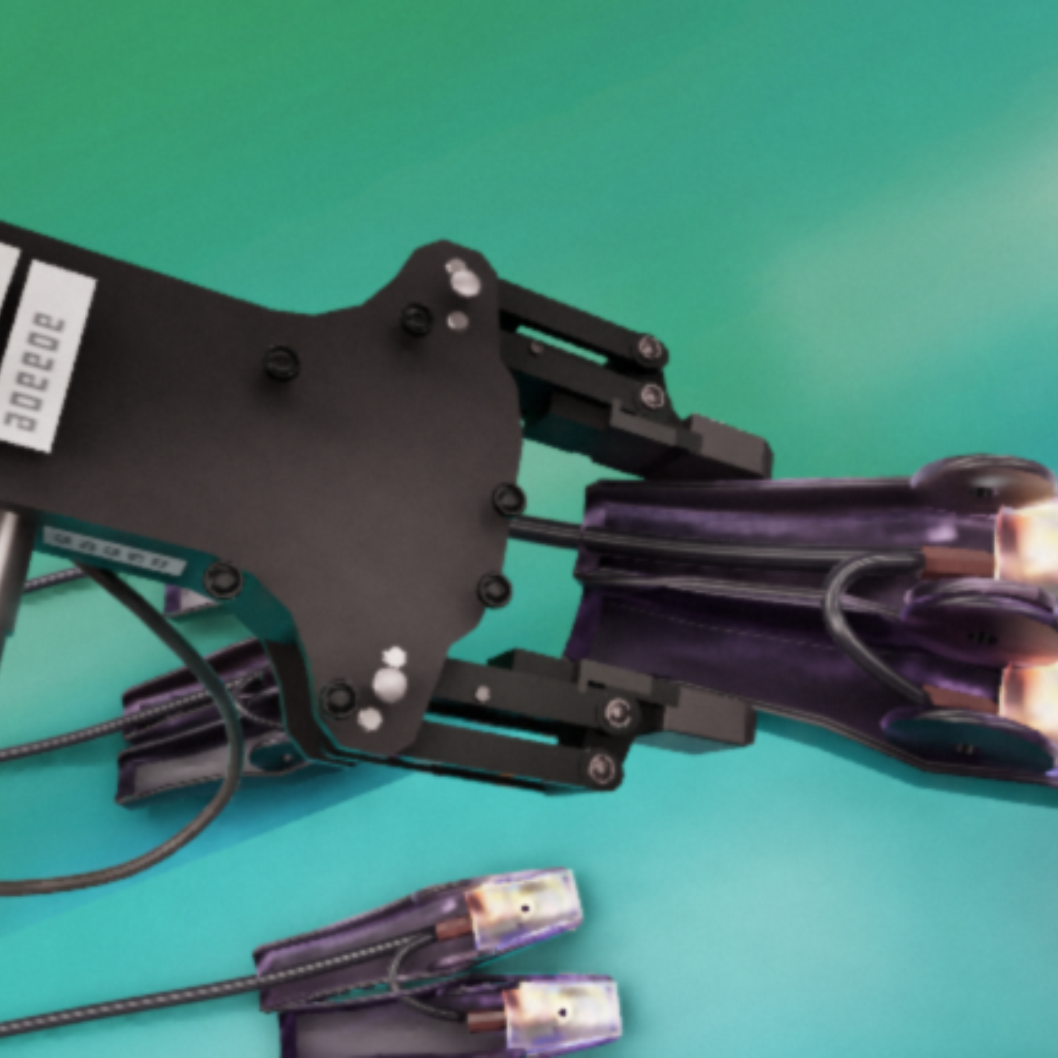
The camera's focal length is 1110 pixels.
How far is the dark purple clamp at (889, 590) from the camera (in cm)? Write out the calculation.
Actual span ≈ 5.5 cm
Edges: (865, 766), (905, 475)
Span in the image = √((905 - 865)² + (766 - 475)²) = 294 px
Distance from the camera = focal length × actual span / span in the image = 1110 × 5.5 / 294 = 20.8 cm
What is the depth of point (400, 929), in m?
0.392
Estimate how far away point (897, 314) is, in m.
0.449
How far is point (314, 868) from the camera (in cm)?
40.9
